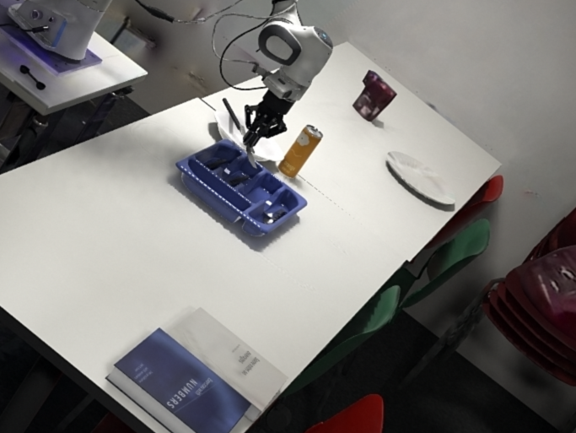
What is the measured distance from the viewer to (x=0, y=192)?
2899mm

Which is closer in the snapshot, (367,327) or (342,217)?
(367,327)

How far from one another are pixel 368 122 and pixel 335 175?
0.628 metres

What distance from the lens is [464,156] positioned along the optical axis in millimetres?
5003

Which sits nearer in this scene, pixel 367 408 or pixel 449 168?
pixel 367 408

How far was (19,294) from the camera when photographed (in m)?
2.630

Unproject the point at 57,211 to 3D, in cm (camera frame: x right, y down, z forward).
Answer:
(-48.5, -1.1, 297.4)

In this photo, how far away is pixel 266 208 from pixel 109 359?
41.34 inches

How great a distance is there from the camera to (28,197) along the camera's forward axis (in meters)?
2.952

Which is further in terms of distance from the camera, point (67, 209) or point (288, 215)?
point (288, 215)

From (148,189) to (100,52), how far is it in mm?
616

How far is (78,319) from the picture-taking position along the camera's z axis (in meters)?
2.679

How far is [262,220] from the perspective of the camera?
353.8 centimetres

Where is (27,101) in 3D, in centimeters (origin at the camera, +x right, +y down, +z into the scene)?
(-61.4, -27.0, 332.8)

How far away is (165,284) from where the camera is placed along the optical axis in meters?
2.984

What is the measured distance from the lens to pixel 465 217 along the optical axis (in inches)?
182.33

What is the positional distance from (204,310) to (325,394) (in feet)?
4.676

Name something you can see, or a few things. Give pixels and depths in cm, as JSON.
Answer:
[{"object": "blue cutlery tray", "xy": [266, 200], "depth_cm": 362.3}, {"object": "white plate", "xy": [441, 193], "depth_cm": 449.3}, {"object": "blue book", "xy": [185, 404], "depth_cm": 258.1}, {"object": "white book", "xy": [190, 335], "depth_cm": 280.0}]
